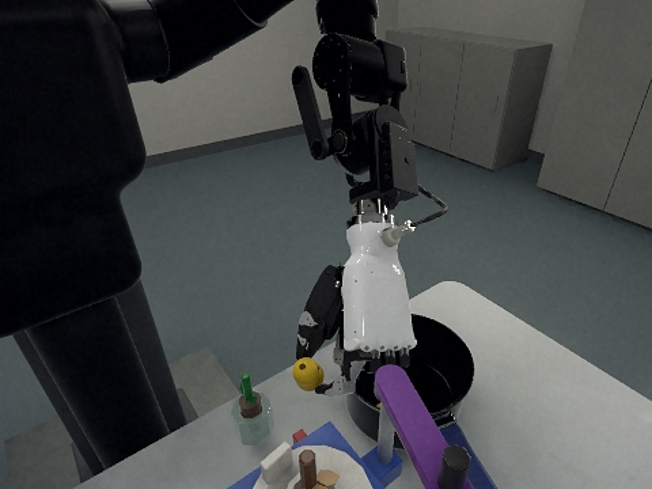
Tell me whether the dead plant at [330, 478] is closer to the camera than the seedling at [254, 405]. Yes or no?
yes
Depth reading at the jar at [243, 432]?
0.532 m
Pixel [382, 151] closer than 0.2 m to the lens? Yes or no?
no
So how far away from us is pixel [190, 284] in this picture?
2.048 m
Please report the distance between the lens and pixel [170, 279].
2.088 m
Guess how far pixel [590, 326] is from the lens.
1.716 m
